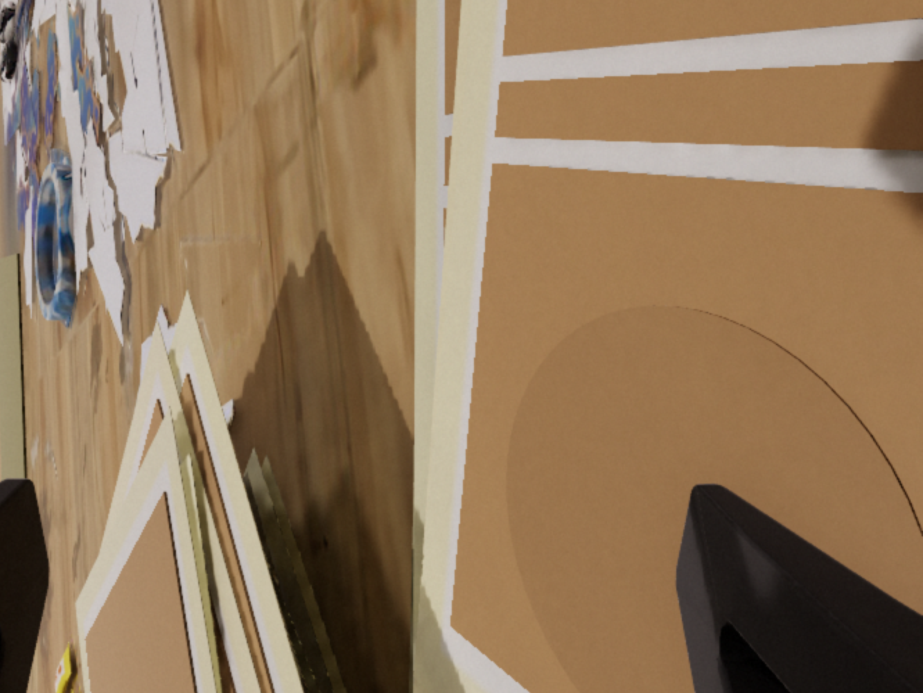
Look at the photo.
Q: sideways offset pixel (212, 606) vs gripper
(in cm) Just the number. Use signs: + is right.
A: -4.3
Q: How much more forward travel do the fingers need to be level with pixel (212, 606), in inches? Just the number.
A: 4.7
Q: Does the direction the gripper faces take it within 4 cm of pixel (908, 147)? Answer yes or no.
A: No
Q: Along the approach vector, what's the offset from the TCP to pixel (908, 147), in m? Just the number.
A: 0.038
